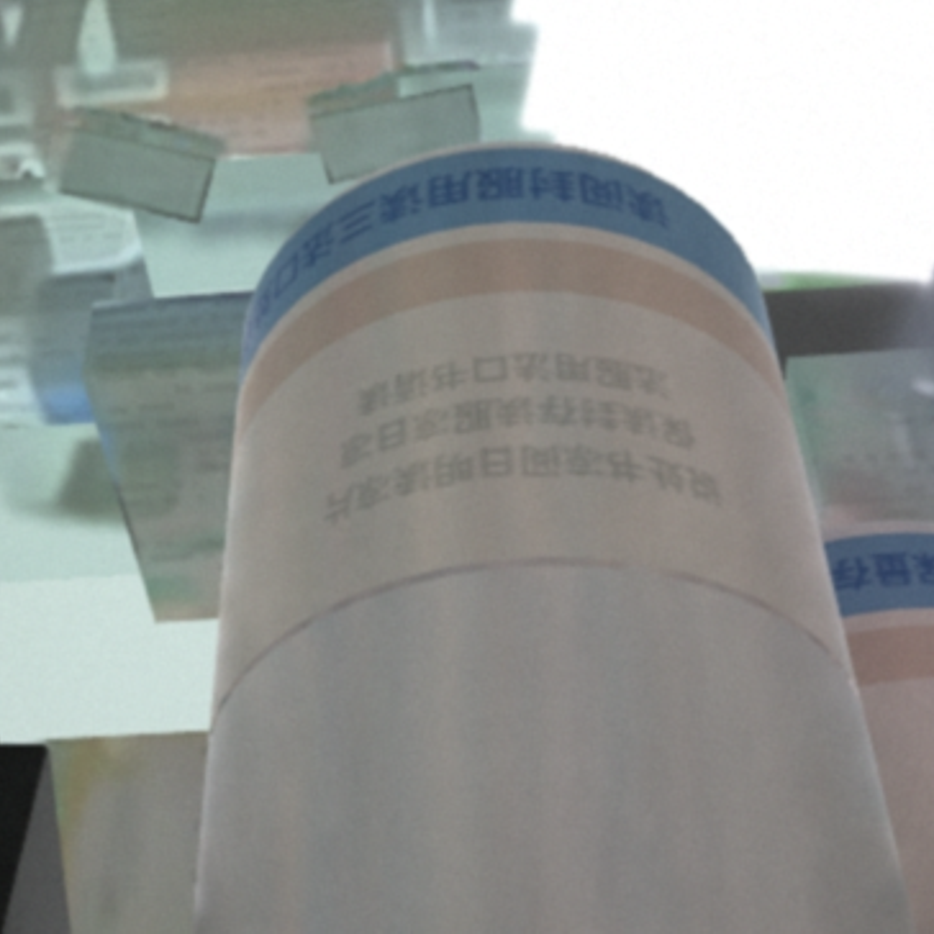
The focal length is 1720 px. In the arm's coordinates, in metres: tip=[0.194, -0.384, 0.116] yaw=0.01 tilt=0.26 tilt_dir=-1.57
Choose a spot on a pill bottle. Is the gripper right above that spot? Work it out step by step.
Pill bottle: pixel (627, 360)
Spot straight below the gripper: (496, 405)
Error right in the image ~ 0.006 m
Error up in the image ~ 0.023 m
Image right, in the arm's axes = (cos(yaw), sin(yaw)) = (cos(0.01), sin(0.01)) = (1.000, 0.010)
Image up, in the arm's axes = (-sin(yaw), cos(yaw)) = (-0.010, 1.000)
Move = error right * image right + error up * image up = 0.006 * (1.000, 0.010) + 0.023 * (-0.010, 1.000) = (0.006, 0.023) m
Target = tip + move = (0.194, -0.384) + (0.006, 0.023) = (0.200, -0.361) m
Distance to move = sqrt(0.006**2 + 0.023**2) = 0.024 m
Lined up (within 0.02 m)? 0.024 >= 0.02, so no
